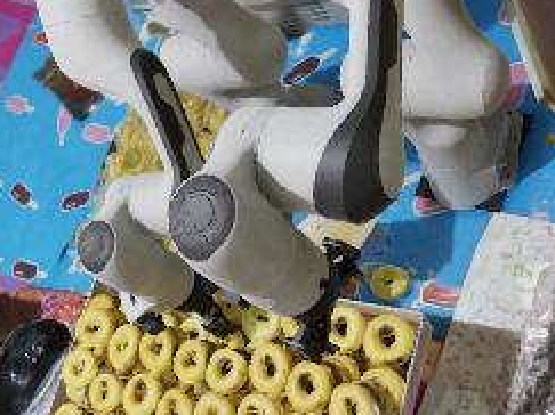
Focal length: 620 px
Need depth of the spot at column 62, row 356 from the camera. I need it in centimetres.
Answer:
about 150.1 centimetres
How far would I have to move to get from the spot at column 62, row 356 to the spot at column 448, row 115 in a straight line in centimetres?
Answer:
about 109.5 centimetres
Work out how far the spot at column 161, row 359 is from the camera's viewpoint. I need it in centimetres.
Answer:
about 105.0 centimetres
